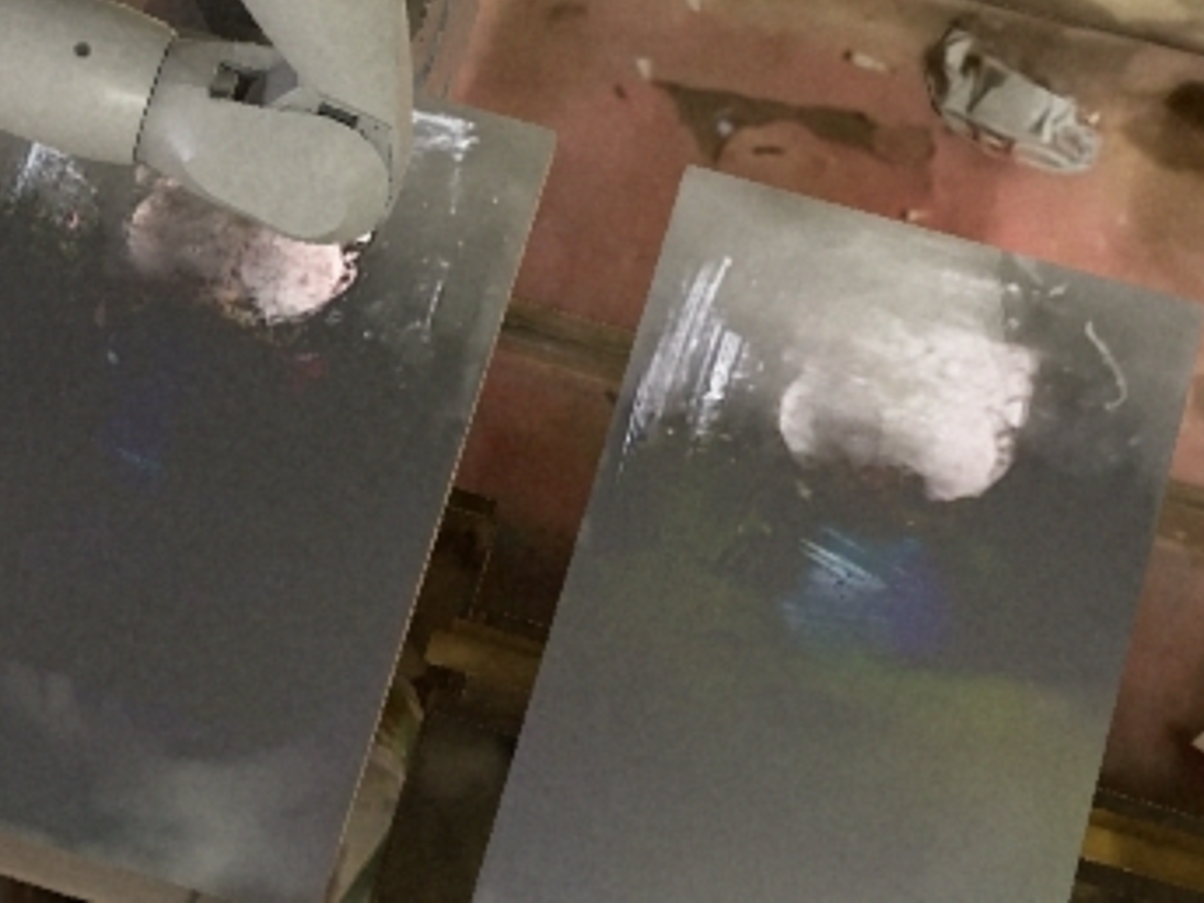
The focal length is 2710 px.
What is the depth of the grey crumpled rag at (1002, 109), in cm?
300.5
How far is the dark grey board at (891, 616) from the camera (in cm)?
196.3
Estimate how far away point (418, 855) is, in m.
2.205
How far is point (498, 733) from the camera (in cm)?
223.1
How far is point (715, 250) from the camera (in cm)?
204.3
